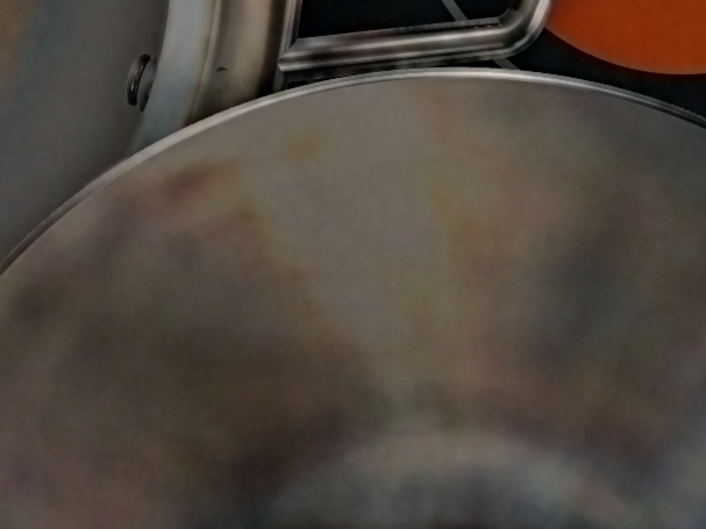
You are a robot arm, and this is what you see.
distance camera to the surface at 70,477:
6.9 cm
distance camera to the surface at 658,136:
6.6 cm
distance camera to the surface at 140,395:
6.8 cm
